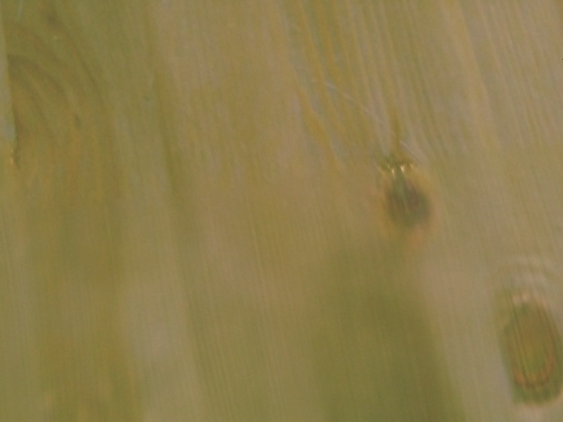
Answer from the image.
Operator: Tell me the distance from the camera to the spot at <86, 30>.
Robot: 18.6 cm
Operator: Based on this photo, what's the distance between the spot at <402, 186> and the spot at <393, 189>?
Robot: 0.3 cm
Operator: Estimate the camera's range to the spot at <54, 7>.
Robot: 18.7 cm
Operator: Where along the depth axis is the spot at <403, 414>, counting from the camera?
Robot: 16.6 cm
